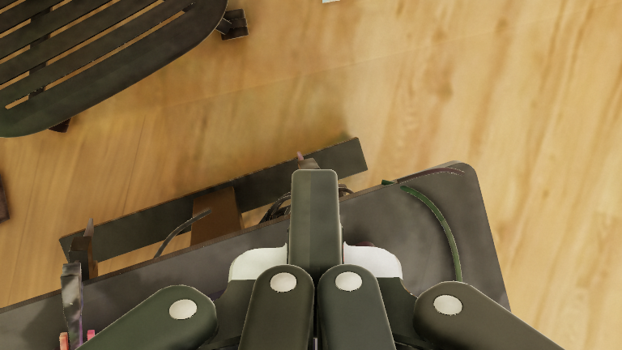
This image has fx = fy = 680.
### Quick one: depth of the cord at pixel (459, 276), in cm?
Approx. 69.3 cm.

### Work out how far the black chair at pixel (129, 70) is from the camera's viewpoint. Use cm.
Approx. 85.9 cm.

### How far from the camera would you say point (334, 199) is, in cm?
Approx. 15.7 cm.

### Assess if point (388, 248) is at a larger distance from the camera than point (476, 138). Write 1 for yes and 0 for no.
0

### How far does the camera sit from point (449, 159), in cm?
Approx. 147.8 cm.

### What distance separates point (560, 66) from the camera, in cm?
Approx. 148.4 cm.

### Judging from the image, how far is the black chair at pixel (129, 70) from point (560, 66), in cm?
Approx. 99.6 cm.

